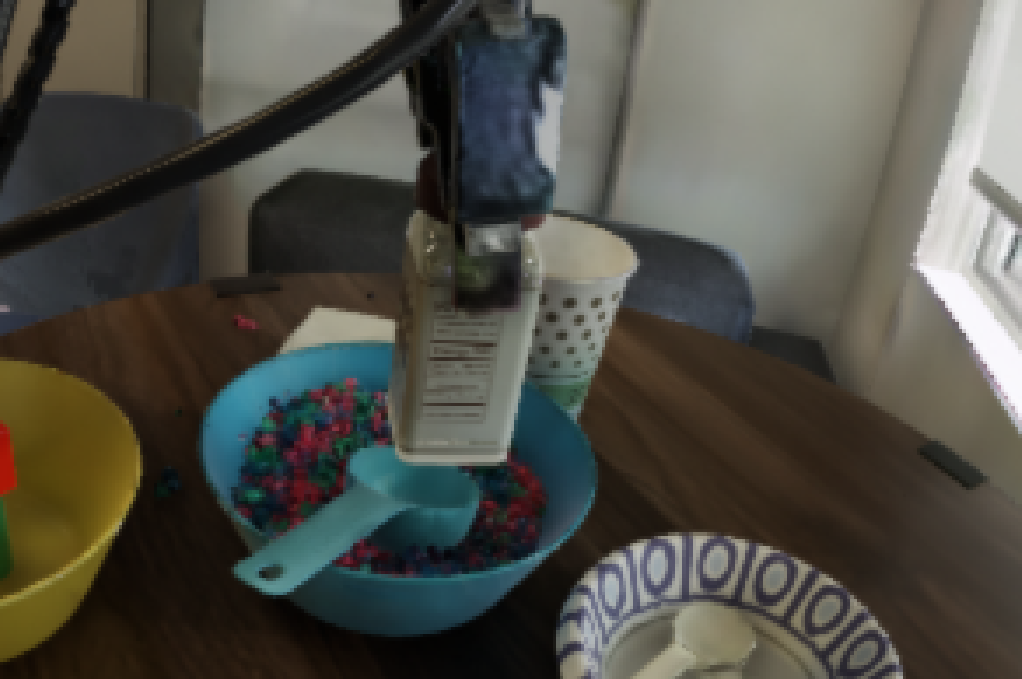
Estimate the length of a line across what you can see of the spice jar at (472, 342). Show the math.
Actual span: about 4.7 cm
Edge pixels: (396, 334), (528, 349)
Apparent span = sqrt((528 - 396)^2 + (349 - 334)^2) = 133 px
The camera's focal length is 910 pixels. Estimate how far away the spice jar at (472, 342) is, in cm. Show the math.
Depth = focal length * actual span / apparent span = 910 * 4.7 / 133 = 32.2 cm
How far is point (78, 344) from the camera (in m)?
0.565
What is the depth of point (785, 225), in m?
1.846
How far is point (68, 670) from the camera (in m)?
0.335
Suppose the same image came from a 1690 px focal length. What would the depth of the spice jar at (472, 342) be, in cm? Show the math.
Depth = focal length * actual span / apparent span = 1690 * 4.7 / 133 = 59.7 cm
